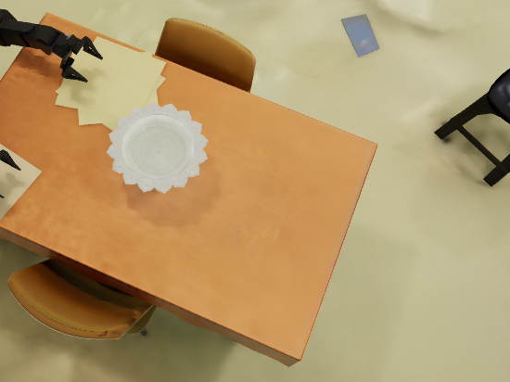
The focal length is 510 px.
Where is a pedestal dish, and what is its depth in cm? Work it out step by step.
Pixel: (146, 146)
Endpoints: (113, 143), (205, 152)
Apparent span = sqrt((205 - 113)^2 + (152 - 143)^2) = 92 px
Physical span ≈ 28.8 cm
Distance = focal length * physical span / apparent span = 510 * 28.8 / 92 = 159.7 cm
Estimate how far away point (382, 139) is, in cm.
268.3
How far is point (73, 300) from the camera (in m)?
1.622
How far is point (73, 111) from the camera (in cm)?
179.0
